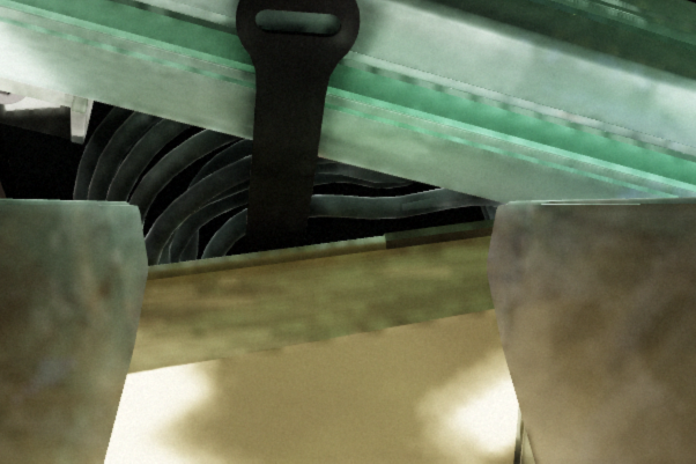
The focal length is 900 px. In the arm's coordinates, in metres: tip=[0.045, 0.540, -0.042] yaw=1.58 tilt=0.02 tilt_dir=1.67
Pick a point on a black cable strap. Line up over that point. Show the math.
Black cable strap: pixel (286, 88)
Where the gripper would land: (310, 37)
Offset right in the image ≈ -0.004 m
Offset up in the image ≈ -0.010 m
Image right, in the arm's axes = (cos(yaw), sin(yaw)) = (cos(1.58), sin(1.58)) = (-0.009, 1.000)
Image up, in the arm's axes = (-sin(yaw), cos(yaw)) = (-1.000, -0.009)
Move = offset right × image right + offset up × image up = -0.004 × (-0.009, 1.000) + (-0.010) × (-1.000, -0.009) = (0.010, -0.004) m
Target = tip + move = (0.045, 0.540) + (0.010, -0.004) = (0.055, 0.536) m
Distance to move = √(0.010² + (-0.004)²) = 0.011 m
Lined up before the move (within 0.02 m)? 0.011 < 0.02, so yes
